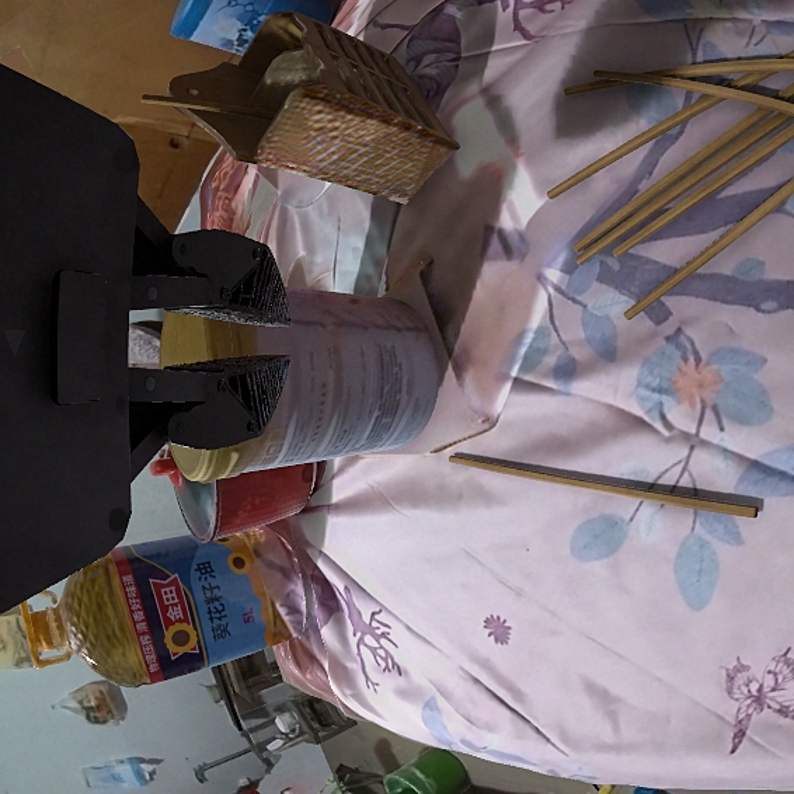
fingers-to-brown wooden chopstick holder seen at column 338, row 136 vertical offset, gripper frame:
137 mm up.
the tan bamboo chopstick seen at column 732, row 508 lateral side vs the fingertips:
Right.
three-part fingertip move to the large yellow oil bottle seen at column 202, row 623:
185 mm to the left, then 285 mm down, then 140 mm forward.
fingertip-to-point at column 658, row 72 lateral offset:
200 mm to the right.
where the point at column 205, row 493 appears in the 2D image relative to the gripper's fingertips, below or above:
Below.
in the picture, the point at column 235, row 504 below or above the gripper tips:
Below.
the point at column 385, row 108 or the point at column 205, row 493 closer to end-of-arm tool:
The point at column 385, row 108.
